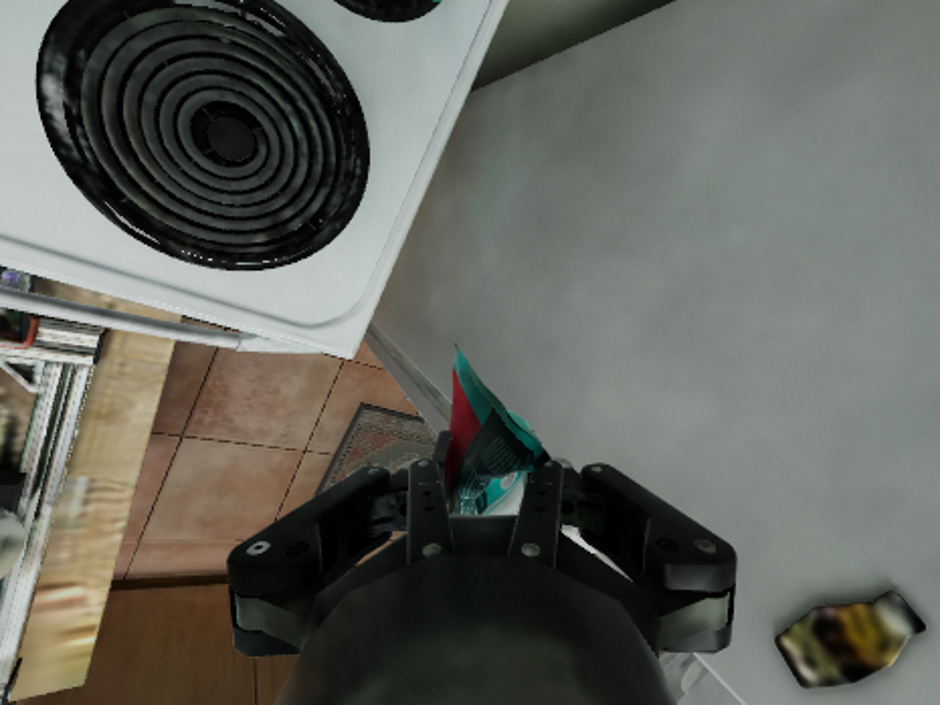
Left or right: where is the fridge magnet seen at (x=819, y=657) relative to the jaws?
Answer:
right
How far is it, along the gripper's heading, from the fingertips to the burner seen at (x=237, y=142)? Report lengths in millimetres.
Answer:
187 mm
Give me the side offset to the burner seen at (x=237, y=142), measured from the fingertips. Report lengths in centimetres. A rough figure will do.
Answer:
left by 23 cm
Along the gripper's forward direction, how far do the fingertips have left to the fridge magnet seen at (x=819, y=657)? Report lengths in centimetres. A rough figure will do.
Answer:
4 cm
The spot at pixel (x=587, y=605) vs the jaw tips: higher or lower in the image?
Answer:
lower
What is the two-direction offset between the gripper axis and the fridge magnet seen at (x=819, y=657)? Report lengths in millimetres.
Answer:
right by 213 mm, down by 156 mm
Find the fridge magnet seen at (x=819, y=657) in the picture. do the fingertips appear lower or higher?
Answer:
higher
